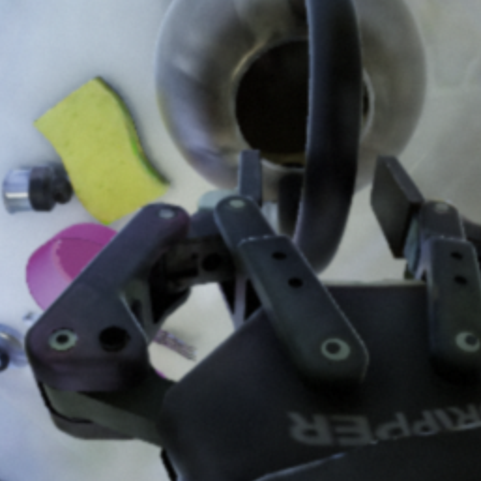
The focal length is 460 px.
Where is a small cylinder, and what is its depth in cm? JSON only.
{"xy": [19, 195], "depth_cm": 38.2}
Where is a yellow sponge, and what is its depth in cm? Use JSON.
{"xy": [88, 126], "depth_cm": 36.4}
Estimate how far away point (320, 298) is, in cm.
8.2
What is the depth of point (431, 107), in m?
0.362
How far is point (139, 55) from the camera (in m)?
0.359
